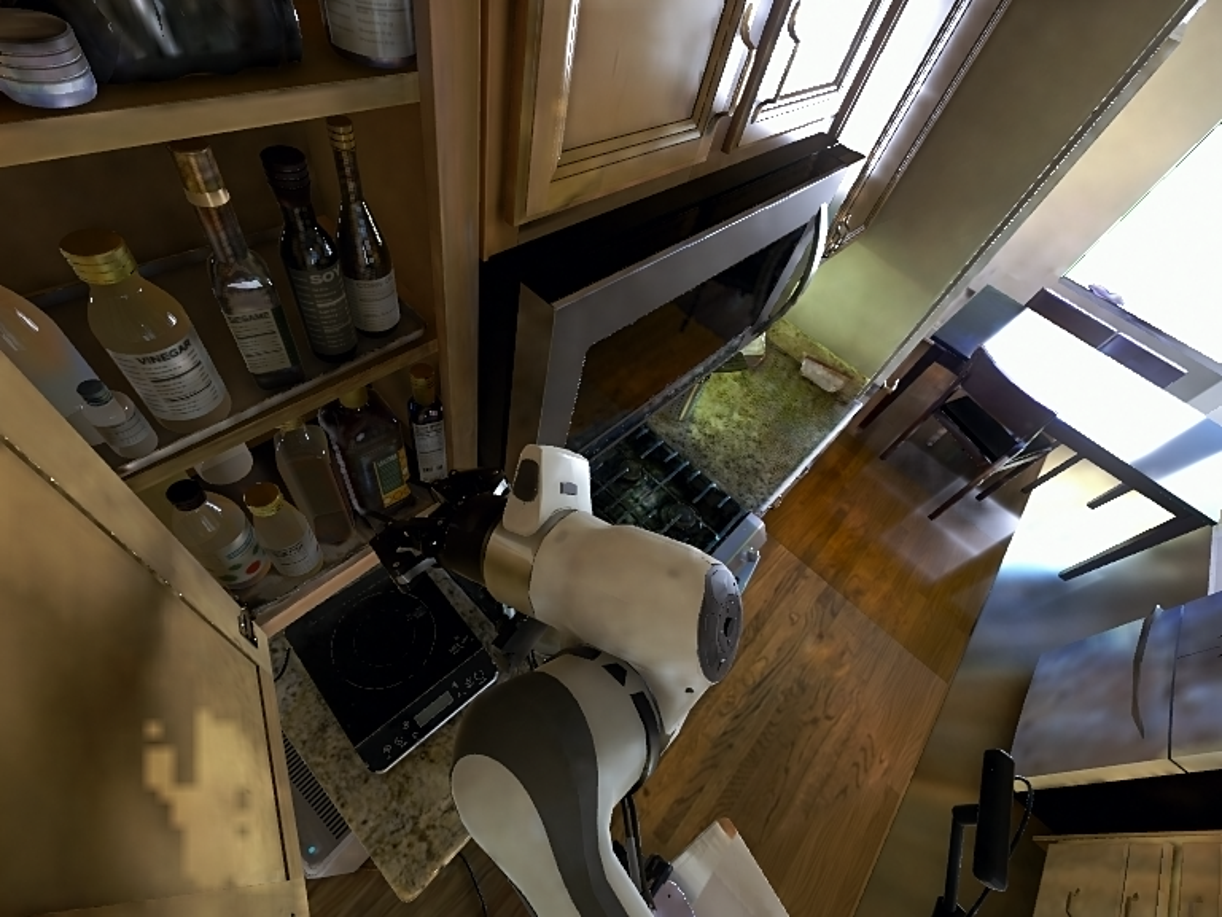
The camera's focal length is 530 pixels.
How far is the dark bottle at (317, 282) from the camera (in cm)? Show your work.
Physical span ≈ 19.2 cm
Endpoints: (274, 146), (343, 361)
Span in pixels = √((343 − 274)² + (361 − 146)²) = 226 px
Depth = focal length × physical span / span in pixels = 530 × 19.2 / 226 = 45.0 cm
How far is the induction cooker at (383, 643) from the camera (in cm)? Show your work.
Physical span ≈ 35.3 cm
Endpoints: (347, 589), (439, 727)
Span in pixels = √((439 − 347)² + (727 − 589)²) = 166 px
Depth = focal length × physical span / span in pixels = 530 × 35.3 / 166 = 112.7 cm
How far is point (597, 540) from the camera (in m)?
0.361
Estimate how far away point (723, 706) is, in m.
2.126
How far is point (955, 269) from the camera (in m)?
1.574
